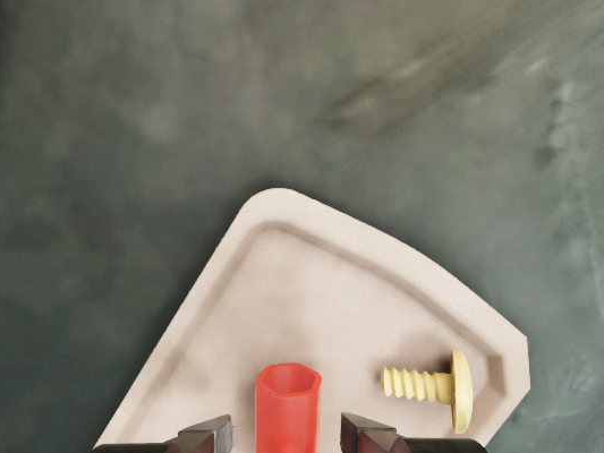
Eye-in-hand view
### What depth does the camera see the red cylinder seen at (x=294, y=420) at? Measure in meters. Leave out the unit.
0.158

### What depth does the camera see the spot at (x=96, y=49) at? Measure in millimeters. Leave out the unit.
160

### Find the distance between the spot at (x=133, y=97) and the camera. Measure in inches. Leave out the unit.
6.5

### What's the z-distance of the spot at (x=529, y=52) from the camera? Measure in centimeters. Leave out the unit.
16.7

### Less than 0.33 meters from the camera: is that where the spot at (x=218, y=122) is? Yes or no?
yes

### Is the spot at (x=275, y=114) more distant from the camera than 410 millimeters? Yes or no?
no

